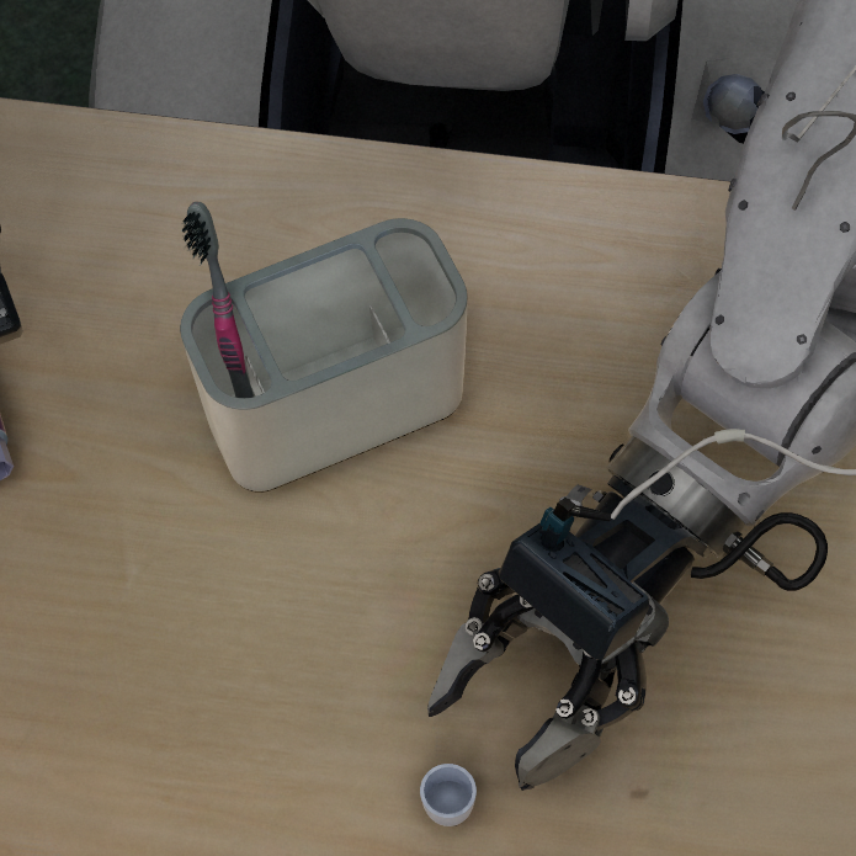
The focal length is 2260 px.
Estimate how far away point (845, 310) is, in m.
1.218
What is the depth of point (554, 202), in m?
1.373
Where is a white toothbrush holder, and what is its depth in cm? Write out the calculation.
Location: (352, 306)
Edges: (202, 405), (468, 298)
Span in pixels = √((468 − 202)² + (405 − 298)²) = 287 px
Real span ≈ 15.3 cm
Depth = focal length × real span / span in pixels = 2260 × 15.3 / 287 = 120.5 cm
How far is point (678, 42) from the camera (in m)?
2.086
